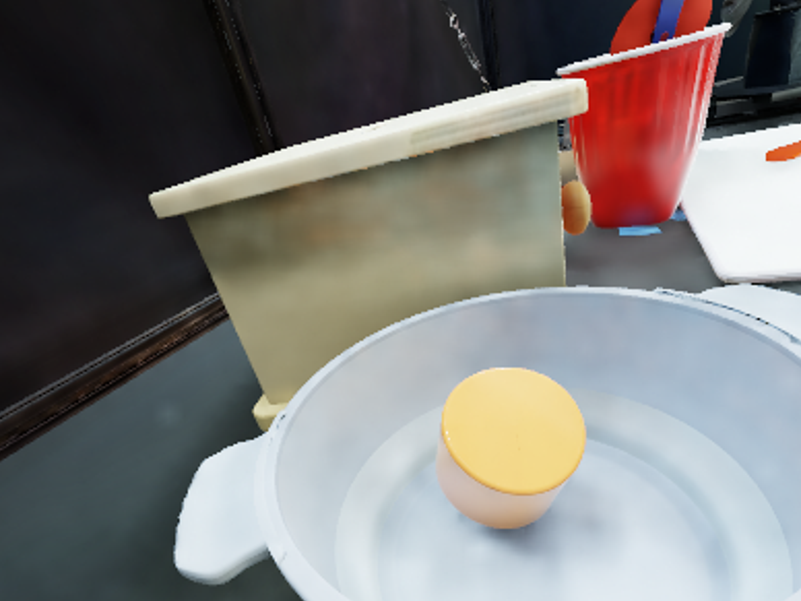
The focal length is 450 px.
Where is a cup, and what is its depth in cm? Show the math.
Position in the image: (622, 135)
Opposite edges: (643, 47), (675, 208)
Apparent size = √((675 − 643)² + (208 − 47)²) = 164 px
Actual size ≈ 10.7 cm
Depth = focal length × actual size / apparent size = 450 × 10.7 / 164 = 29.4 cm
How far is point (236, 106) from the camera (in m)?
0.40
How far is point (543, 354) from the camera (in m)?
0.16
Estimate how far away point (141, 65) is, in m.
0.33
